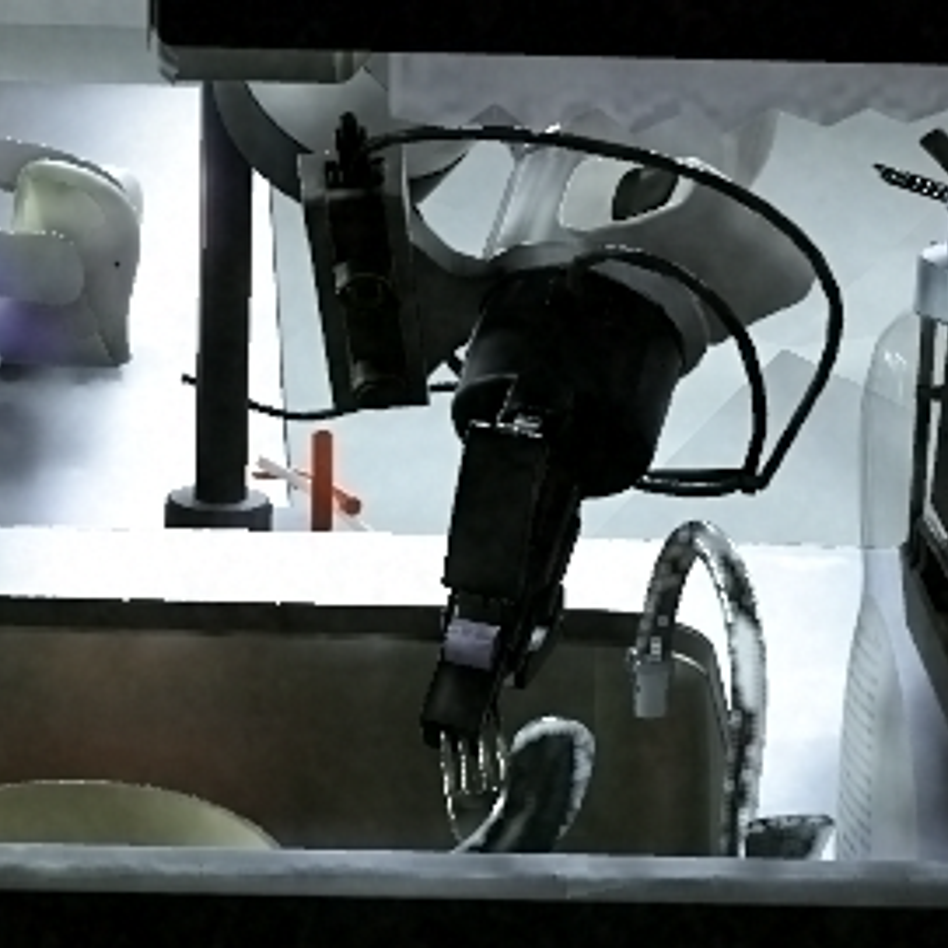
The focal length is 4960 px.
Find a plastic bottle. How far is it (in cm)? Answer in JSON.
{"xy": [918, 669], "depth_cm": 141.8}
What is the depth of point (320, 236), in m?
1.75
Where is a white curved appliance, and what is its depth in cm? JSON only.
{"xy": [78, 218], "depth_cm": 256.8}
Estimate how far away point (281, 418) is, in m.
2.53
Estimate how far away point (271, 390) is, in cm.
260.1
